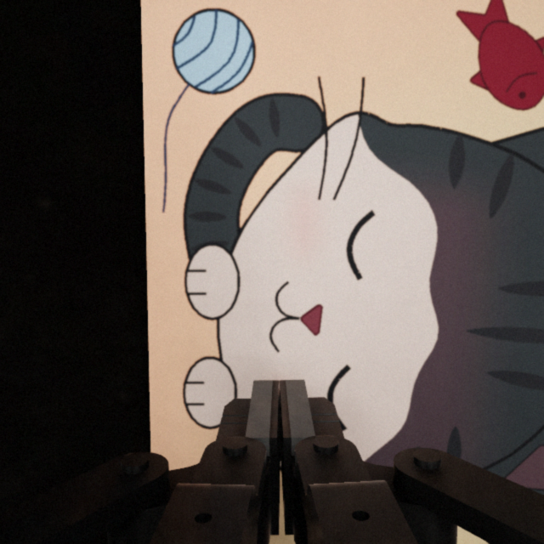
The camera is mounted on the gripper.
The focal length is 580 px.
* **camera range to point column 495, row 543 (meters):** 0.09
* **z offset point column 285, row 255 from point column 216, row 516 (meters):** 0.12
* **distance from camera to point column 130, row 105 (meters):** 0.19
* **3D distance between point column 48, row 223 and point column 285, row 255 (meters):** 0.08
* **measured depth of point column 361, row 452 (meters):** 0.21
* **dist point column 495, row 543 to point column 151, row 105 (meters):** 0.16
* **point column 130, row 105–point column 361, row 452 distance (meters):** 0.15
